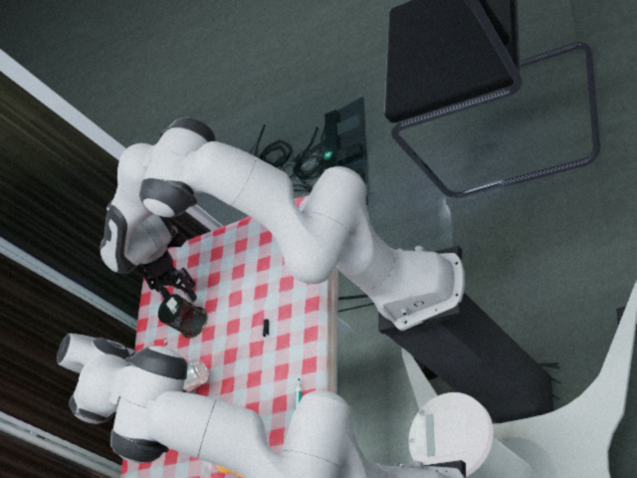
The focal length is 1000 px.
How much distance separates the camera from the black mesh pen holder at pixel (184, 323)?
It's about 8.4 feet away.
Which one is less deep in the scene, pixel (436, 65) or pixel (189, 290)?
Pixel (189, 290) is closest.
Estimate the distance from the camera to pixel (208, 297).
8.7 feet from the camera.
Between the black mesh pen holder at pixel (184, 323) and pixel (189, 290), how far is it?
It comes to 0.3 feet.
